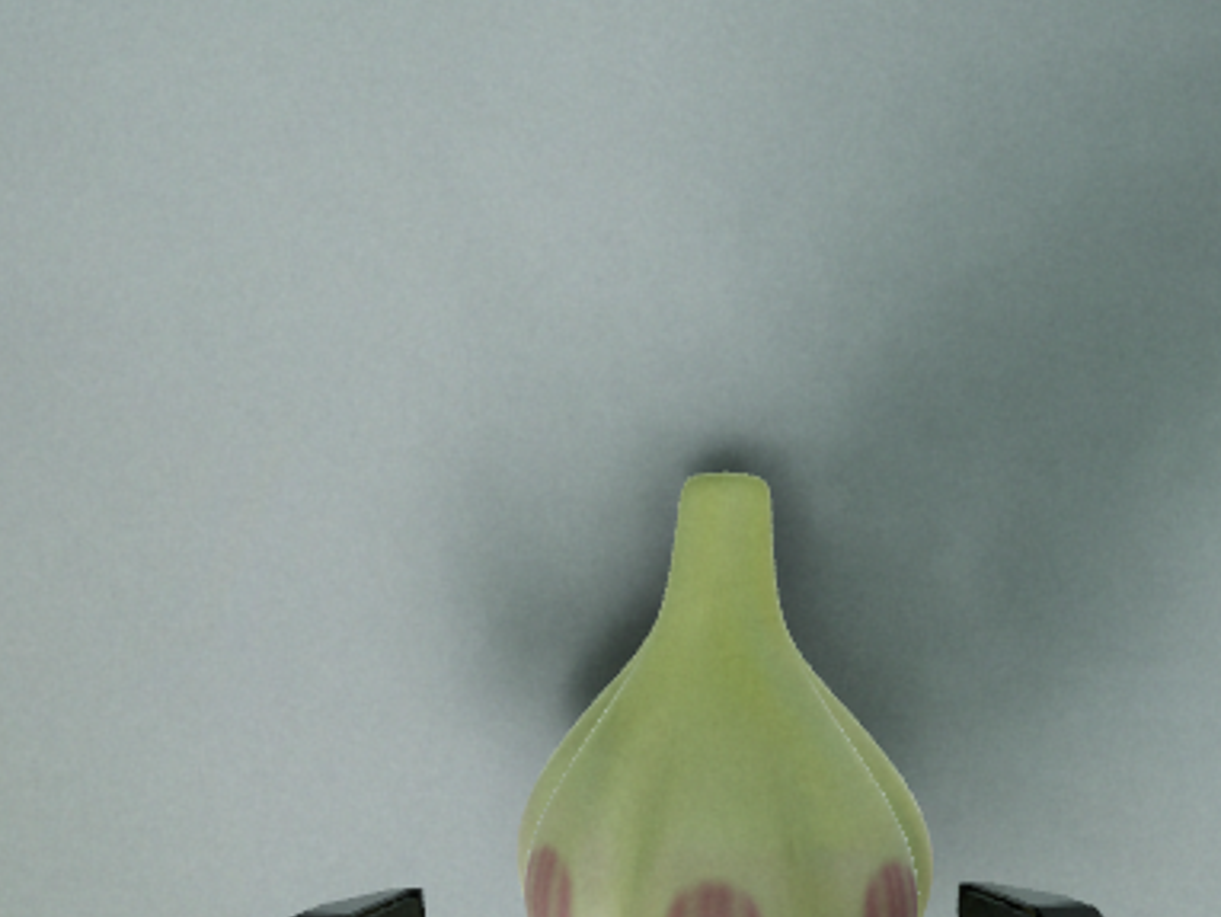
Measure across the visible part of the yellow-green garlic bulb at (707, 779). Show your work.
Actual span: about 5.1 cm
Edge pixels: (518, 868), (849, 713)
Span in pixels = sqrt((849 - 518)^2 + (868 - 713)^2) = 365 px
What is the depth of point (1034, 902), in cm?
12.7
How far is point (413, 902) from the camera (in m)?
0.15
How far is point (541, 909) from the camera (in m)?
0.14
